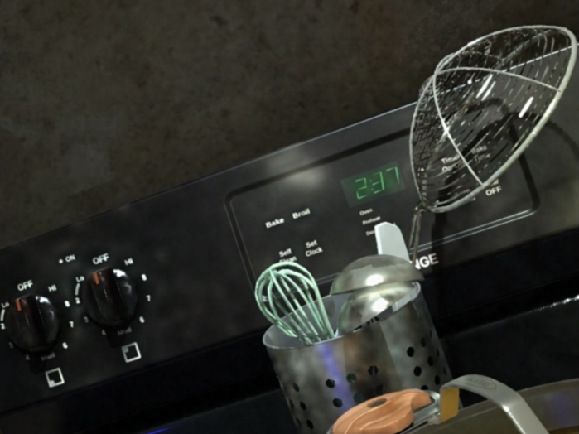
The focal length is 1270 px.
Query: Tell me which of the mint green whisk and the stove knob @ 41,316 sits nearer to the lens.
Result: the mint green whisk
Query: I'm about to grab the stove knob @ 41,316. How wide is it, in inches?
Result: 2.0 inches
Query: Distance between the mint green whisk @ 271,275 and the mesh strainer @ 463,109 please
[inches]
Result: 9.4 inches
